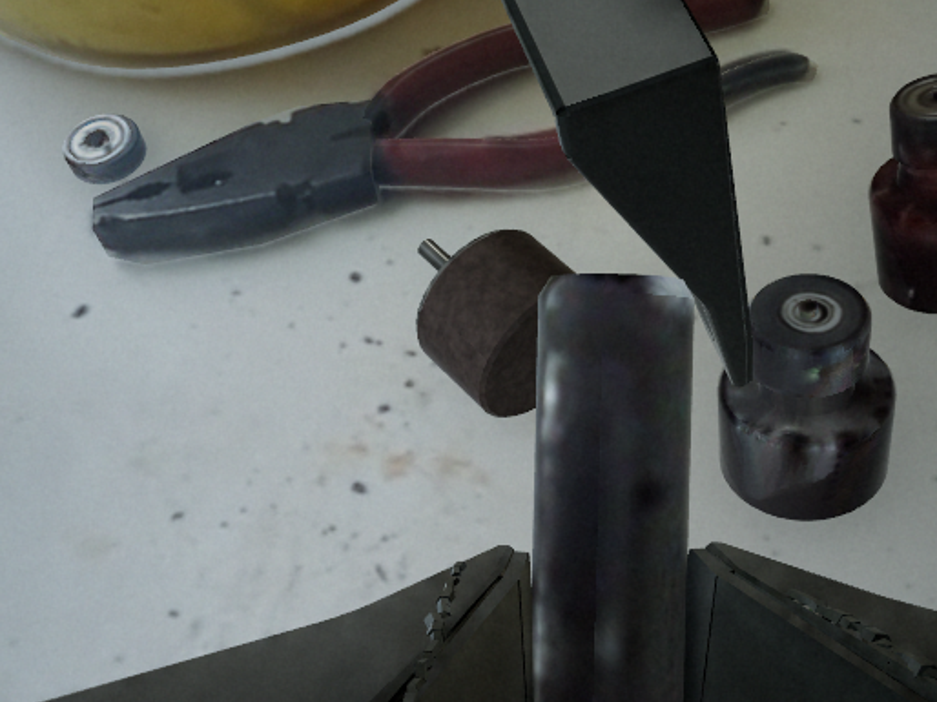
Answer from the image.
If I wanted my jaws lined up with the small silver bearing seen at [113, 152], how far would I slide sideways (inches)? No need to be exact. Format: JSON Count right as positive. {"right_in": -5}
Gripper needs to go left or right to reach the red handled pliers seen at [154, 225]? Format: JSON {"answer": "left"}
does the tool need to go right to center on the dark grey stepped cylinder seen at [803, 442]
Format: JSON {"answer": true}
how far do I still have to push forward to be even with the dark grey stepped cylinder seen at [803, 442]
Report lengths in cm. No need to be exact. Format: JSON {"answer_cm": 12}
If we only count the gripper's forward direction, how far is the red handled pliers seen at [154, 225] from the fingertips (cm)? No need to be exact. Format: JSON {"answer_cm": 21}
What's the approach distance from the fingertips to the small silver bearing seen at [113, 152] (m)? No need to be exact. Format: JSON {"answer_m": 0.24}
